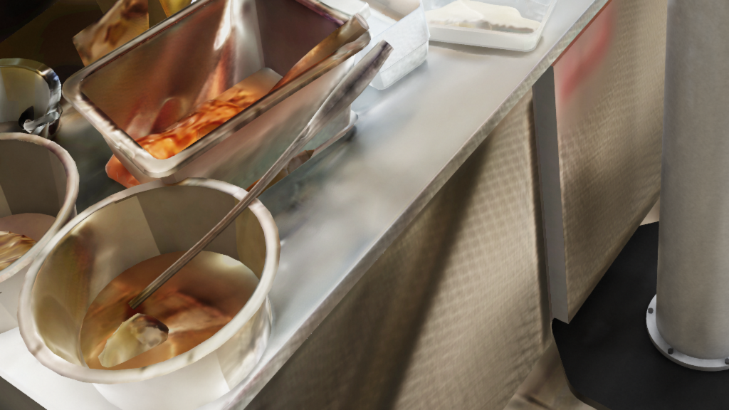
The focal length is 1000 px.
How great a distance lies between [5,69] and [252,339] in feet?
2.142

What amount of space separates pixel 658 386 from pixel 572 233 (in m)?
0.371

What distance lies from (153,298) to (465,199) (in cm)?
43.9

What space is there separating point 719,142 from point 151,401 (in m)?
0.900

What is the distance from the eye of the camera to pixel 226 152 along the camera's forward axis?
1.165m

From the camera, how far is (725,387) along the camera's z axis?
178.9 centimetres

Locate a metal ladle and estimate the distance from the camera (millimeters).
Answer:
(353,81), 1078 millimeters

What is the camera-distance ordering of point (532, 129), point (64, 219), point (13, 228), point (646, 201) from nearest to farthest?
point (64, 219), point (13, 228), point (532, 129), point (646, 201)

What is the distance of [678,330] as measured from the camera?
1805 millimetres

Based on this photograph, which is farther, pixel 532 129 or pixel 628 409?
pixel 628 409

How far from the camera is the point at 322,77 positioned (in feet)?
3.949

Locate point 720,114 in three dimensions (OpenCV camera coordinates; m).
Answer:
(0.504, -0.129, 1.419)

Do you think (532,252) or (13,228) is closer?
(13,228)

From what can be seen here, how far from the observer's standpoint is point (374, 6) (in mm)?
1397

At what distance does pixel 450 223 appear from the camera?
4.327 feet

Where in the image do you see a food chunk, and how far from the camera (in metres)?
[141,340], 1.075 metres

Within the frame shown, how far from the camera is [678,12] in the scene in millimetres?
1359

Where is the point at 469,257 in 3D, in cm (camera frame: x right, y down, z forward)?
(14.7, 7.3, 139.9)

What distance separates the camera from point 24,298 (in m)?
1.050
